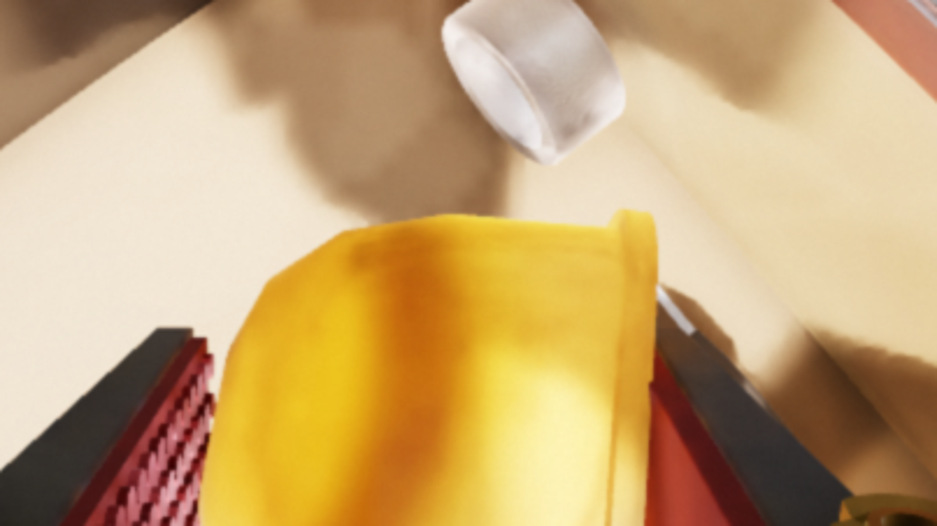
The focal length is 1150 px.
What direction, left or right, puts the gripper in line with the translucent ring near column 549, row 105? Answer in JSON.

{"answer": "right"}

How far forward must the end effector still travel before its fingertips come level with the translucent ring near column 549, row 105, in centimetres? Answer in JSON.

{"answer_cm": 9.0}

